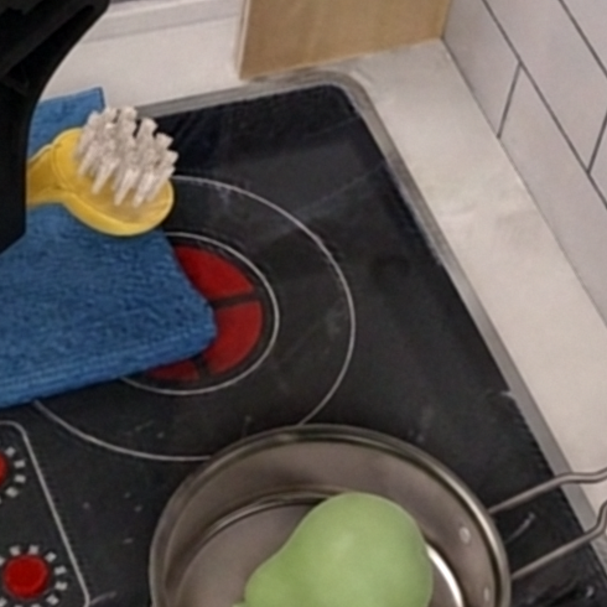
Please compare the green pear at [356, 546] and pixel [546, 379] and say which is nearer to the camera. The green pear at [356, 546], by the look of it.
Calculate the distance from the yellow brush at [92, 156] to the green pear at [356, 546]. Looks like 5.7 inches.
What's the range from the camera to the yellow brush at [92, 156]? 26.0 inches from the camera.
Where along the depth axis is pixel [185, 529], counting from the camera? It's roughly 24.7 inches from the lens.
